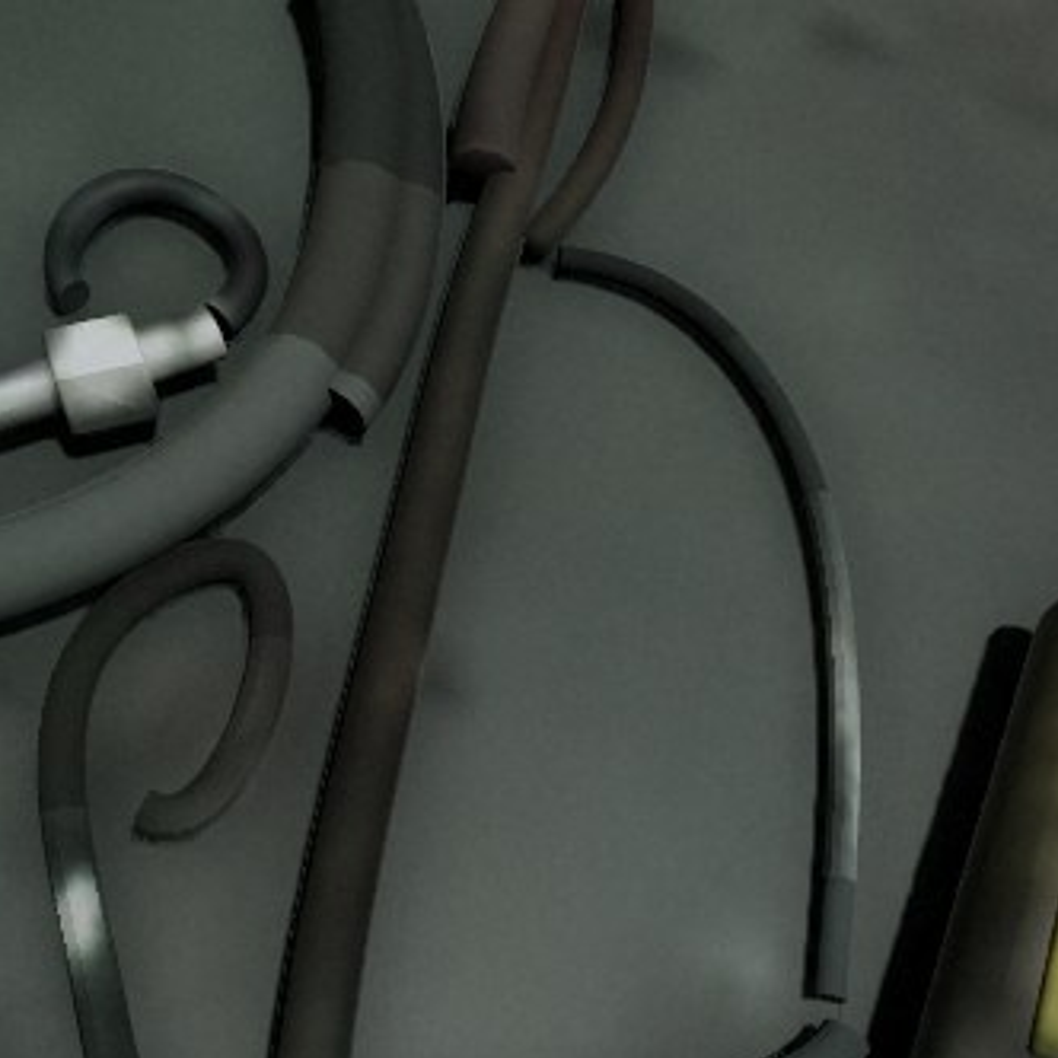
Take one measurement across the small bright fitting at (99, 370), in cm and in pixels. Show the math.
Real span ~ 1.5 cm
Endpoints: (89, 322), (113, 429)
Span in the image = sqrt((113 - 89)**2 + (429 - 322)**2) = 110 px
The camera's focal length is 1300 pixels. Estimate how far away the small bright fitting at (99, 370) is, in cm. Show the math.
Depth = focal length * real span / span in the image = 1300 * 1.5 / 110 = 17.7 cm
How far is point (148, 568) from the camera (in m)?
0.17
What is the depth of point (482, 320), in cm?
18.8
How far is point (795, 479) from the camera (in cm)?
18.9
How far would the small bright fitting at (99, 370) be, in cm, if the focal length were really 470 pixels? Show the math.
Depth = focal length * real span / span in the image = 470 * 1.5 / 110 = 6.4 cm
